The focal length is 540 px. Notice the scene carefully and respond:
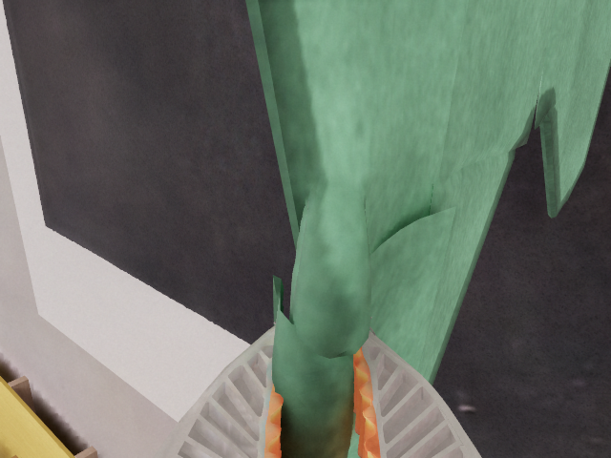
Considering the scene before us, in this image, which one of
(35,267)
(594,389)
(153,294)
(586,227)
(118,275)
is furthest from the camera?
(35,267)

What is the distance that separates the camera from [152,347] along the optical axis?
873mm

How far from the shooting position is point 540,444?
1.429 feet

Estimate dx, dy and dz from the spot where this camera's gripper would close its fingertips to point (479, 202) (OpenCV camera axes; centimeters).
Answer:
(5.0, -3.2, 6.1)

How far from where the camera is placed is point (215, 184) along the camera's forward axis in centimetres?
61.7

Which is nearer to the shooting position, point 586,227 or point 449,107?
point 449,107

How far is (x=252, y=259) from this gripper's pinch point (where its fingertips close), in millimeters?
516

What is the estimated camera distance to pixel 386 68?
100 millimetres

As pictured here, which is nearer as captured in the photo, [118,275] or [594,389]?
[594,389]

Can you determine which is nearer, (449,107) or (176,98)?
(449,107)

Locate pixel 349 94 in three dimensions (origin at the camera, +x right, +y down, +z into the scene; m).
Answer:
(0.008, -0.023, 0.094)

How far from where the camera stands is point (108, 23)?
2.175 feet

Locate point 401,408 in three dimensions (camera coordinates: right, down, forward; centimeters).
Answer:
(1.4, 2.6, 8.0)

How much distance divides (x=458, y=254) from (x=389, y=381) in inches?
3.17

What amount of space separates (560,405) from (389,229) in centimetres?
37.7

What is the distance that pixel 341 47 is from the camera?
0.309 ft

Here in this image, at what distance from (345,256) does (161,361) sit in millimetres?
843

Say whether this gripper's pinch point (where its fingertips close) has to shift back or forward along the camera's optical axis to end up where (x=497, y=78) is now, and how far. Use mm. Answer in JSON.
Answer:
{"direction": "forward", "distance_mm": 44}

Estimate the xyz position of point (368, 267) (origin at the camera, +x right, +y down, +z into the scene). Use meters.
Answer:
(0.010, 0.006, 0.084)

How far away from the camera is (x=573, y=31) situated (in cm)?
19.5

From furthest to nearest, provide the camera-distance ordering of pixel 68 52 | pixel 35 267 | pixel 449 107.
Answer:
pixel 35 267, pixel 68 52, pixel 449 107

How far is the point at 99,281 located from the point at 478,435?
0.69m

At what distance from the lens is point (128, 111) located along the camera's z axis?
2.267 ft

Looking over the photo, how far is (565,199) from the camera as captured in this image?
0.922ft

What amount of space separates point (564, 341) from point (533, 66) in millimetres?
290

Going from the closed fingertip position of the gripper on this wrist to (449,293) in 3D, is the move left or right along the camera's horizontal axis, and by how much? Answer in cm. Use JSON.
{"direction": "right", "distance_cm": 4.0}

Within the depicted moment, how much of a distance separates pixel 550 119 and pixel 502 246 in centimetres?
22.0
